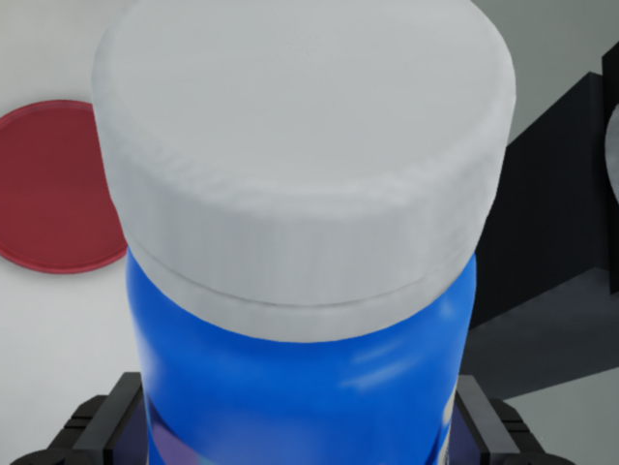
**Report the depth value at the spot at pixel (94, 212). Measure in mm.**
334 mm

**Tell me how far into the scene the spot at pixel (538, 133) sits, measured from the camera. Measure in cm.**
51.3 cm

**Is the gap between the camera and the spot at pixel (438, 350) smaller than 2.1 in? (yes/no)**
no

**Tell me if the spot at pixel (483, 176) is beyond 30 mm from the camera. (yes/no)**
yes

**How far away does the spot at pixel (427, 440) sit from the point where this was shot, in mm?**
95 mm

